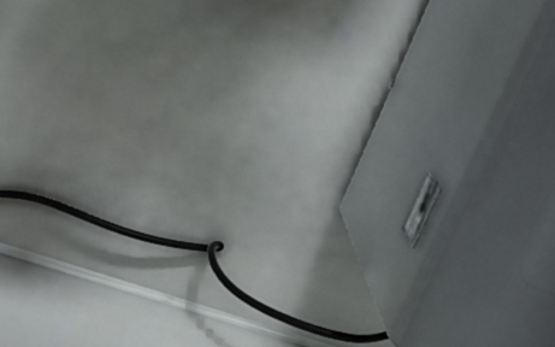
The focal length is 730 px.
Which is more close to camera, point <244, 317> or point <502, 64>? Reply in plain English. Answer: Point <502, 64>, it seems.
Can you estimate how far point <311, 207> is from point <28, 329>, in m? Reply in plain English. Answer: roughly 0.240 meters
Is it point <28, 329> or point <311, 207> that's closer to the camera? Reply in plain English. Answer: It's point <28, 329>.
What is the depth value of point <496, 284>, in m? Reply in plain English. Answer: Roughly 0.401 meters.
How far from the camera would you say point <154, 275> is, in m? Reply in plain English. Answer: It's about 0.656 meters away.
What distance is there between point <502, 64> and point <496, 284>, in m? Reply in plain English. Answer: Best guess: 0.124 meters.
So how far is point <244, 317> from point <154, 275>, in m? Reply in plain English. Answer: Looks like 0.089 meters.
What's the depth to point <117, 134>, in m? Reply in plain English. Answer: Maybe 0.617 meters.
